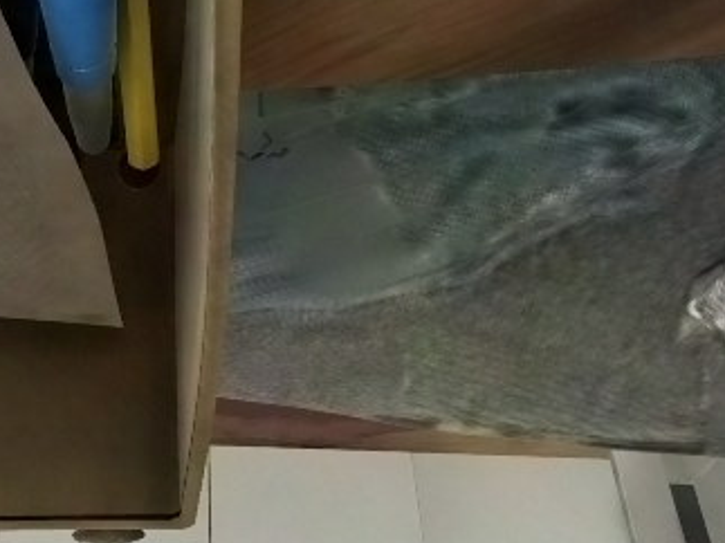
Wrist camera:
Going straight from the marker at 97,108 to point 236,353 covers 100.8 centimeters.
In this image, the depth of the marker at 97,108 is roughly 21.0 centimeters.
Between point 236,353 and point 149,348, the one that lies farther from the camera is point 236,353.
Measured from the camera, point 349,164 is 92.8 centimeters away.
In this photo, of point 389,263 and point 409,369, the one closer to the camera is point 389,263.
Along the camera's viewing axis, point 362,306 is 114.5 centimeters out.
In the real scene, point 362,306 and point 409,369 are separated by 14.1 centimeters, point to point.
